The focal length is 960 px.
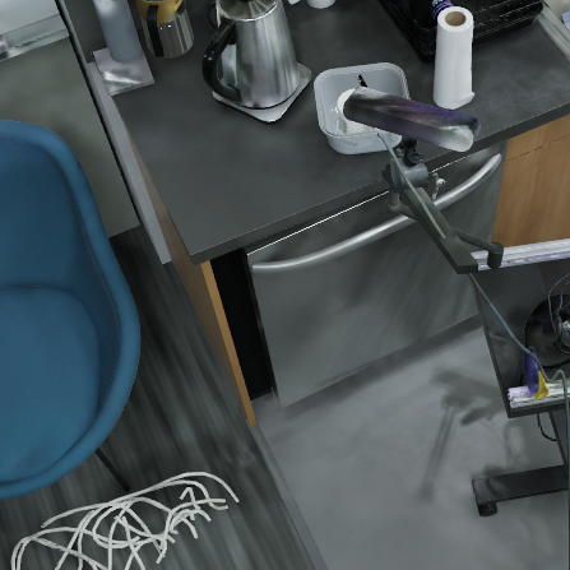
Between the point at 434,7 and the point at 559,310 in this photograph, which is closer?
the point at 559,310

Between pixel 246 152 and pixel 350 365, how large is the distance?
2.369 feet

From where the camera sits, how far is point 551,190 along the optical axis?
2.233 m

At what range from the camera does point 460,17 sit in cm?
180.7

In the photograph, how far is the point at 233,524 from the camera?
2422 mm

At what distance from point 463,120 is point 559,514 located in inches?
57.54

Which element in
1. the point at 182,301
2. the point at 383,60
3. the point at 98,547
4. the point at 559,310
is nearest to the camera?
the point at 559,310

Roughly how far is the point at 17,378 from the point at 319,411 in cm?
78.9

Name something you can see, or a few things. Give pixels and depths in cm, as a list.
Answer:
- glass coffee carafe (171, 33): 202.8 cm
- silver electric kettle (262, 56): 185.6 cm

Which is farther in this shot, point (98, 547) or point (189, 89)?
point (98, 547)

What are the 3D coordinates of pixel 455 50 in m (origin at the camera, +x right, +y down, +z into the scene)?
(0.320, -0.439, 1.814)

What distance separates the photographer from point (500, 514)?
2.371 metres

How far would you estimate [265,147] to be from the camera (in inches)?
76.27

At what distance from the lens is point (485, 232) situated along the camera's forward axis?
2.210 meters

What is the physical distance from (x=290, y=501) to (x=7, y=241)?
948 millimetres

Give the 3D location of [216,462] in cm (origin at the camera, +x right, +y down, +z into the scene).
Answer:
(-18.0, 46.4, 251.6)

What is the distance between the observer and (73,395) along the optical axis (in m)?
2.199

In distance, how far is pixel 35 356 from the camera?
7.407 ft
